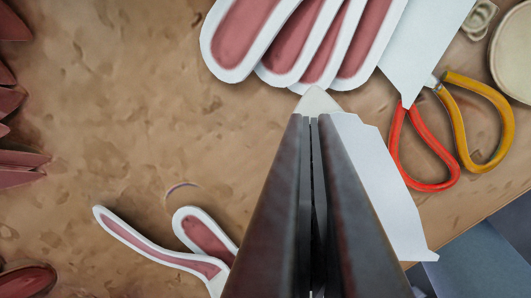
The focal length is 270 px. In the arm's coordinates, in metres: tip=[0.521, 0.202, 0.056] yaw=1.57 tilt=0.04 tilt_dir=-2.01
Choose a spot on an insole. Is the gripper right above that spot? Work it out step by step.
Insole: at (263, 12)
Where the gripper would land: (311, 121)
Offset right in the picture ≈ -0.038 m
Offset up in the picture ≈ 0.053 m
Picture right, in the arm's axes = (cos(yaw), sin(yaw)) = (cos(1.57), sin(1.57)) = (0.001, 1.000)
Picture up, in the arm's axes = (-sin(yaw), cos(yaw)) = (-1.000, 0.001)
Move = offset right × picture right + offset up × picture up = -0.038 × (0.001, 1.000) + 0.053 × (-1.000, 0.001) = (-0.053, -0.038) m
Goal = tip + move = (0.521, 0.202) + (-0.053, -0.038) = (0.468, 0.164) m
Length of the move = √((-0.053)² + (-0.038)²) = 0.065 m
Lined up (within 0.02 m)? 0.065 ≥ 0.02, so no
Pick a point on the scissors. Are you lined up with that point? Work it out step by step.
Scissors: at (440, 93)
Where the gripper would land: (311, 121)
Offset right in the picture ≈ 0.110 m
Offset up in the picture ≈ -0.009 m (as if seen from straight overhead; perspective puts the point's pixel above the landing spot)
Picture right, in the arm's axes = (cos(yaw), sin(yaw)) = (cos(1.57), sin(1.57)) = (0.001, 1.000)
Picture up, in the arm's axes = (-sin(yaw), cos(yaw)) = (-1.000, 0.001)
Move = offset right × picture right + offset up × picture up = 0.110 × (0.001, 1.000) + (-0.009) × (-1.000, 0.001) = (0.009, 0.110) m
Goal = tip + move = (0.521, 0.202) + (0.009, 0.110) = (0.530, 0.312) m
Length of the move = √(0.009² + 0.110²) = 0.110 m
Lined up (within 0.02 m)? 0.110 ≥ 0.02, so no
